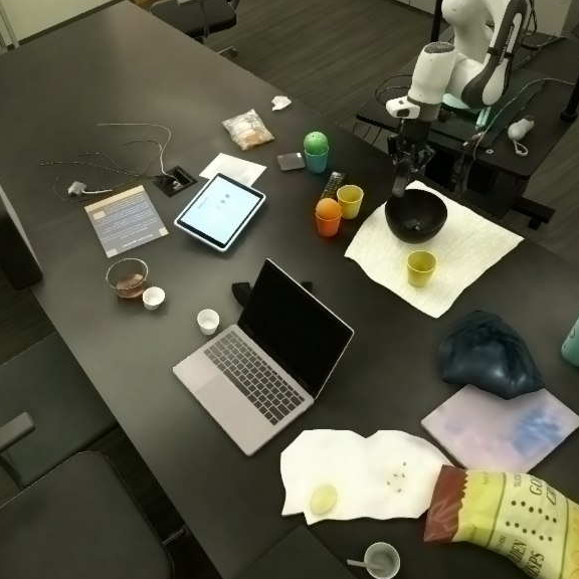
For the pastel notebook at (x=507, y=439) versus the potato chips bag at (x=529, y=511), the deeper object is the pastel notebook.
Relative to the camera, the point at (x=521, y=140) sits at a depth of 1.9 m.
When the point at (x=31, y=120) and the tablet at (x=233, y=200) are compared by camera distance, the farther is the point at (x=31, y=120).
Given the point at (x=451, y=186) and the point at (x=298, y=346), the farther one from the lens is the point at (x=451, y=186).
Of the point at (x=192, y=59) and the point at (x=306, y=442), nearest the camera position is the point at (x=306, y=442).
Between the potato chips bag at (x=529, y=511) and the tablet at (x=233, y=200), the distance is 1.1 m.
